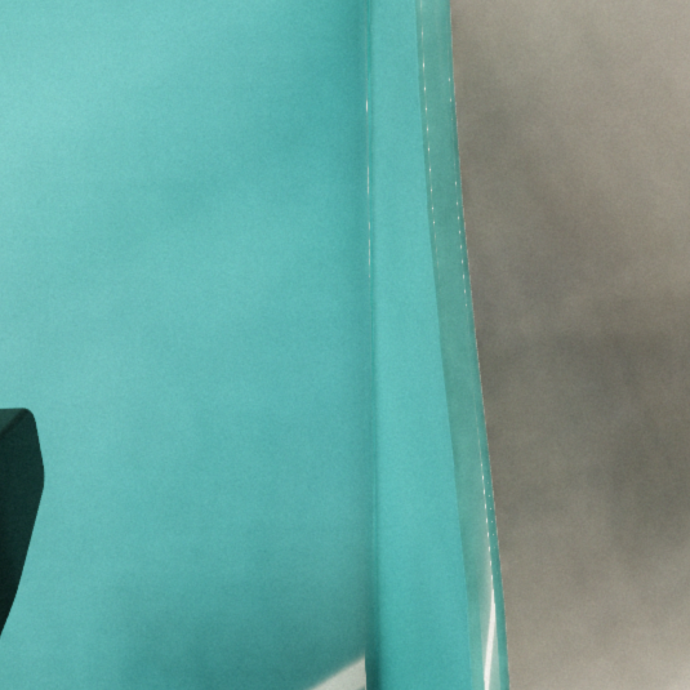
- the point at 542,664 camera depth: 18 centimetres
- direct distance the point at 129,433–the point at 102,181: 5 centimetres
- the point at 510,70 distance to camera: 19 centimetres
